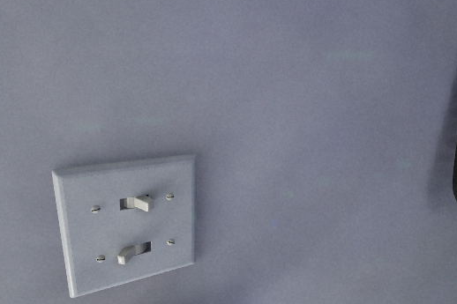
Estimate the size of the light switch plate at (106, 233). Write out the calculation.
True size ≈ 11.2 cm
Opposite edges: (61, 233), (196, 218)
Apparent size = √((196 − 61)² + (233 − 218)²) = 136 px
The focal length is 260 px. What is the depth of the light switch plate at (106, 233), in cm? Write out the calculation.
Depth = focal length × true size ÷ apparent size = 260 × 11.2 ÷ 136 = 21.4 cm
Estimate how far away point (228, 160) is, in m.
0.247
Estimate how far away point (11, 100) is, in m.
0.169
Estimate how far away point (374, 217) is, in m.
0.368
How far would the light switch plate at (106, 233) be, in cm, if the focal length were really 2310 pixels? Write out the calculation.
Depth = focal length × true size ÷ apparent size = 2310 × 11.2 ÷ 136 = 190.2 cm
